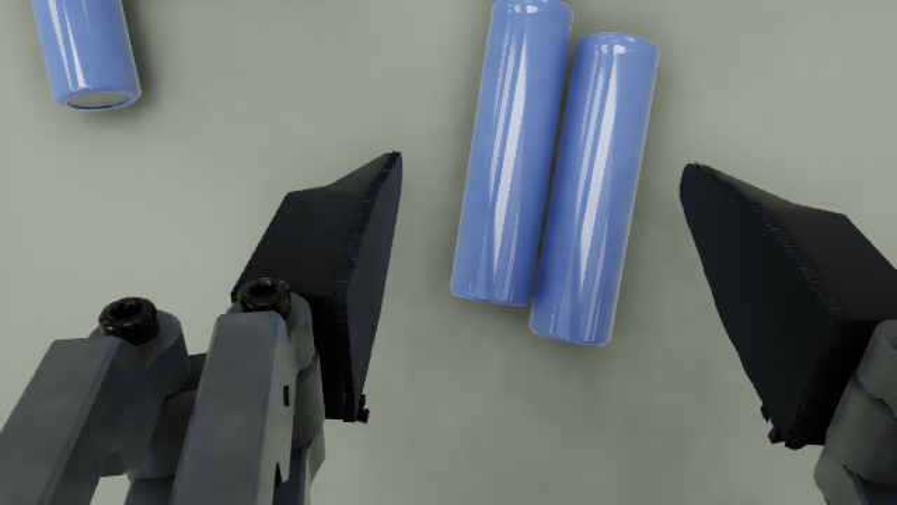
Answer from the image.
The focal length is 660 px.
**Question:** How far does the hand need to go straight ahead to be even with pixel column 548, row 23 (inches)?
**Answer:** 0.8 inches.

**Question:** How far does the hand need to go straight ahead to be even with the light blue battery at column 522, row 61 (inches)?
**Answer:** 0.6 inches.

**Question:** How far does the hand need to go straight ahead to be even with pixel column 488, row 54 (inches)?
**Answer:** 0.8 inches.

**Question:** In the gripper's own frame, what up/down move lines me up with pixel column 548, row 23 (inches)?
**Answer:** 0.9 inches up.

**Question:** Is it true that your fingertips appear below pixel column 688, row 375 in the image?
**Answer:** No.

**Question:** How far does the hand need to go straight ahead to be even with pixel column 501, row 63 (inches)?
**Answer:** 0.7 inches.

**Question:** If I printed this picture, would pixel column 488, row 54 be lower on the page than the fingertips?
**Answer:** No.

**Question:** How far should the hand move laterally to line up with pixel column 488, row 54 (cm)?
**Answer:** 1.0 centimetres left.

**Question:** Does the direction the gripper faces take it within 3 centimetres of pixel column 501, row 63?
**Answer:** Yes.

